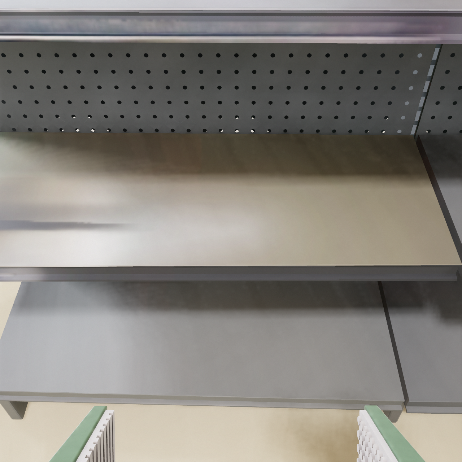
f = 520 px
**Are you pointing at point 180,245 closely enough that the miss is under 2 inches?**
no

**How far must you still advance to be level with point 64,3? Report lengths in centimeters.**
Point 64,3: 21.1 centimeters.

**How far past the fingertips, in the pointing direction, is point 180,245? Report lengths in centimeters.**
It's 44.2 centimeters.

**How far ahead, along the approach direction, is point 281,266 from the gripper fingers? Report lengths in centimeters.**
42.4 centimeters.

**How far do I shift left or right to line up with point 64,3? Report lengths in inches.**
5.1 inches to the left, more or less.

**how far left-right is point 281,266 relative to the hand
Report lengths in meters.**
0.059 meters to the right to line up with point 281,266.

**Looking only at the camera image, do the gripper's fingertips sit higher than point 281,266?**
No.

